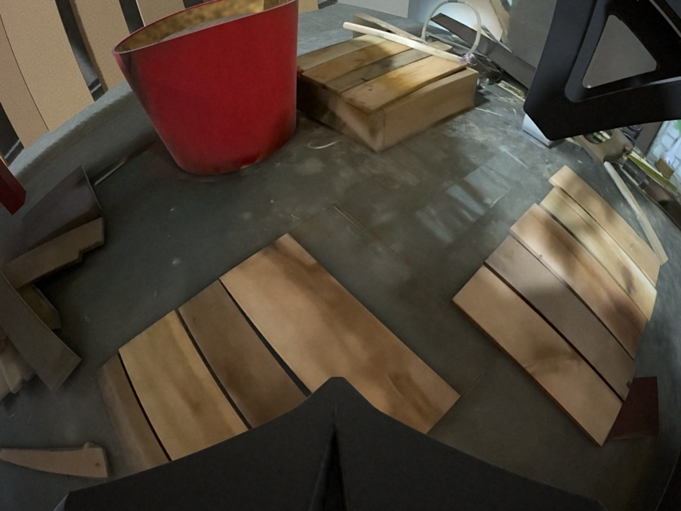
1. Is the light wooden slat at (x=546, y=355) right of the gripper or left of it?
I'd say right.
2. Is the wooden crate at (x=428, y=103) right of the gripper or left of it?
I'd say right.
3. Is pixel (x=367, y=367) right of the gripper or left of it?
I'd say right.
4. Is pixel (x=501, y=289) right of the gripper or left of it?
I'd say right.
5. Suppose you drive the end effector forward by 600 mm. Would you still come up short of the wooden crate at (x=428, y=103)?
no
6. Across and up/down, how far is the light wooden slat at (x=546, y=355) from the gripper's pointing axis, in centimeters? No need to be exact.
It's 19 cm to the right and 7 cm down.
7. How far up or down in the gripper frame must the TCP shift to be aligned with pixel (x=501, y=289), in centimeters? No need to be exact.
For the arm to point straight at pixel (x=501, y=289), its up/down shift in gripper coordinates is 2 cm down.
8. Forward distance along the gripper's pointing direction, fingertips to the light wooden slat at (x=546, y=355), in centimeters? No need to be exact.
About 13 cm.
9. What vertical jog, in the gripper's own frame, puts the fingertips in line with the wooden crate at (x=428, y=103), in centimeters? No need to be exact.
For the arm to point straight at the wooden crate at (x=428, y=103), its up/down shift in gripper coordinates is 20 cm up.
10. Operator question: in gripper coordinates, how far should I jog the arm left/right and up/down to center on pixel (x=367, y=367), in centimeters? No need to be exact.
To line the gripper up with pixel (x=367, y=367) in its own frame, it should move 2 cm to the right and 7 cm down.
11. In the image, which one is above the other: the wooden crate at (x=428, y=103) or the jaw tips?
The wooden crate at (x=428, y=103) appears above the jaw tips in the image.
